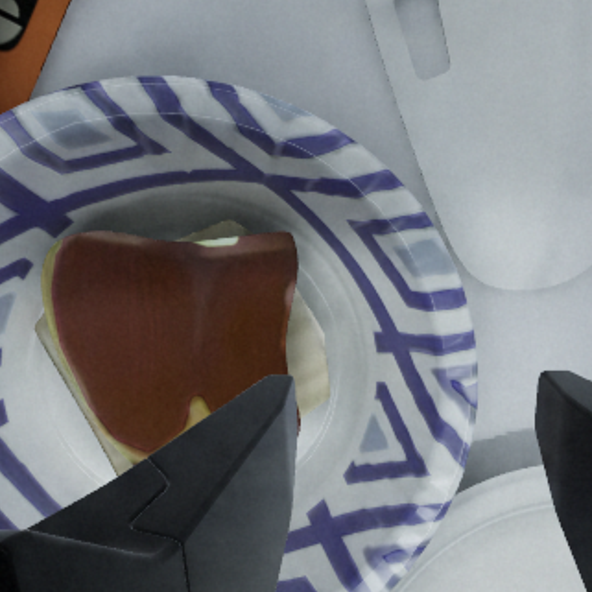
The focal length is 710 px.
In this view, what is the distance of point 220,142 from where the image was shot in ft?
0.568

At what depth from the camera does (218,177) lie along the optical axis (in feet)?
0.621

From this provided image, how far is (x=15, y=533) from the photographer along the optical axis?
0.037m

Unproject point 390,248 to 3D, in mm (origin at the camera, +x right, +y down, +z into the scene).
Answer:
(24, -12, 176)

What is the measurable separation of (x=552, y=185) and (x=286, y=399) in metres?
0.145

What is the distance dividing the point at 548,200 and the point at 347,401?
0.085 m

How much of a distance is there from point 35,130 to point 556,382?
0.408 feet

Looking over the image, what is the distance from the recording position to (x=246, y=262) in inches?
7.27

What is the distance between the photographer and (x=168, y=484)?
0.070 meters

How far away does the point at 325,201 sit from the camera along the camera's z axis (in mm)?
180

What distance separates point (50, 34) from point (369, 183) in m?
0.097

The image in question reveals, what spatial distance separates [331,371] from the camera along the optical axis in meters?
0.208

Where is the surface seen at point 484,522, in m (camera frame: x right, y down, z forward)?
(0.055, 0.066, 0.202)

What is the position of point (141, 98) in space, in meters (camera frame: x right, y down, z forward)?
(-0.035, -0.044, 0.164)

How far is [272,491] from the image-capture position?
8.8 centimetres

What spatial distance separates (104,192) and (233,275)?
0.041 m

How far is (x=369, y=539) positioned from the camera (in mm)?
182
